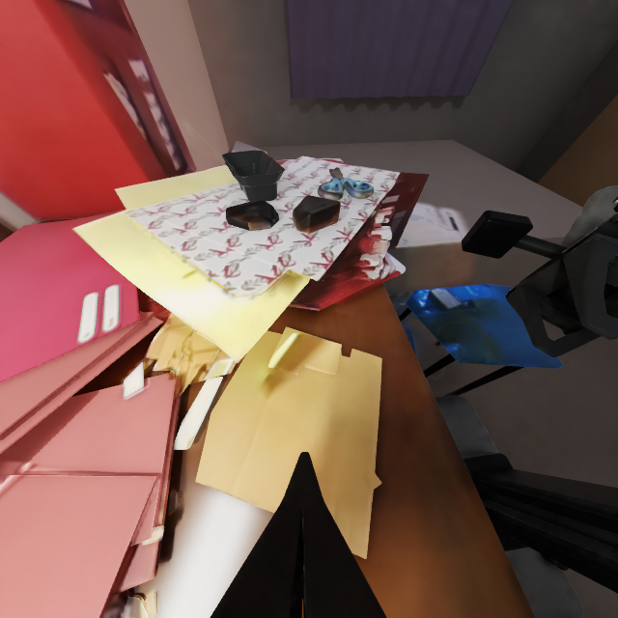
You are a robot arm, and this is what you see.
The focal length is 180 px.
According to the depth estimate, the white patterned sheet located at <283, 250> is 14.5 cm from the camera.
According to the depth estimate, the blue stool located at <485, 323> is 49.3 cm from the camera.
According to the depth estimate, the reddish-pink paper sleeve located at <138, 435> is 13.1 cm from the camera.
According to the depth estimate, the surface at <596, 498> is 27.8 cm from the camera.
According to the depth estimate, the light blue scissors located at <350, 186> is 21.5 cm from the camera.
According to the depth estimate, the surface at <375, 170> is 27.0 cm from the camera.
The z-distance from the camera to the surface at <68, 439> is 12.9 cm.
